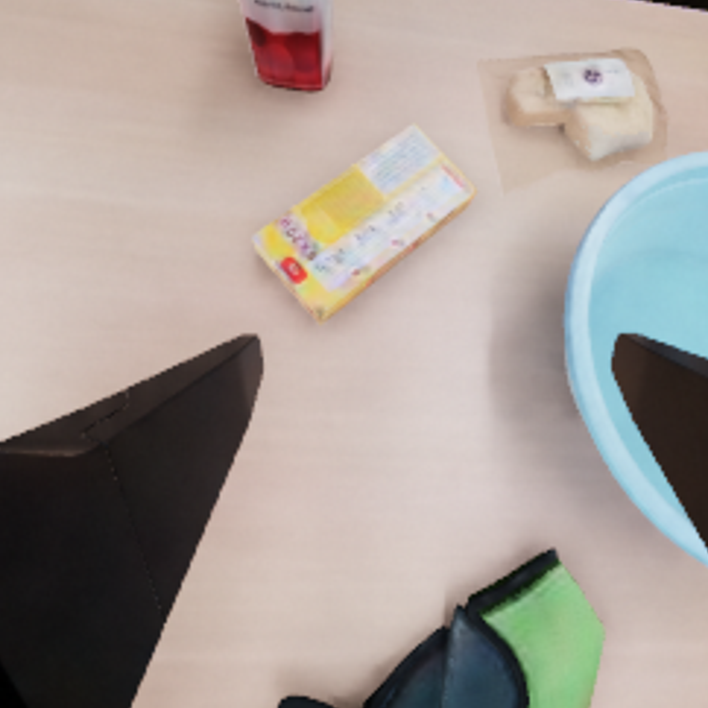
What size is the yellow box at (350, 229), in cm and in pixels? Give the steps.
Real span ~ 15.2 cm
Opposite edges: (284, 283), (444, 154)
Span in the image = sqrt((444 - 284)**2 + (283 - 154)**2) = 206 px
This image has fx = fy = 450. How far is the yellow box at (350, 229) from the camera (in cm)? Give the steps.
Distance from the camera = focal length * real span / span in the image = 450 * 15.2 / 206 = 33.2 cm
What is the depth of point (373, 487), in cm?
29.9
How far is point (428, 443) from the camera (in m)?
0.311
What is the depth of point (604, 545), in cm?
30.8
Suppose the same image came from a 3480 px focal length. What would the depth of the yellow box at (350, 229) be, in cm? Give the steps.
Distance from the camera = focal length * real span / span in the image = 3480 * 15.2 / 206 = 256.8 cm
